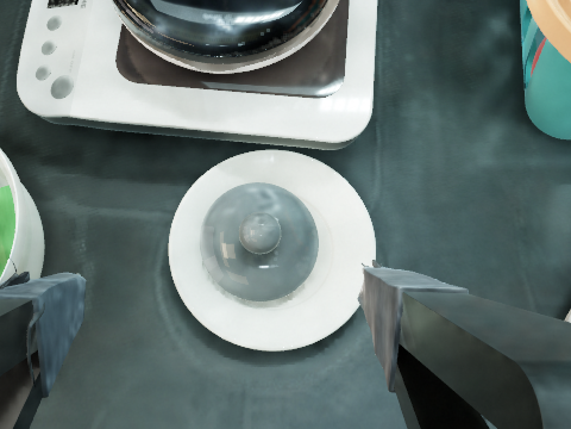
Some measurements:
Operator: Is the gripper to the left of the kettle lid at x=268, y=237 in the image?
Robot: yes
Operator: Is the gripper to the left of the surface at x=199, y=213 in the image?
Robot: no
Operator: Is the gripper to the left of the surface at x=515, y=197 in the image?
Robot: yes
Operator: Is the gripper to the left of the surface at x=303, y=98 in the image?
Robot: yes
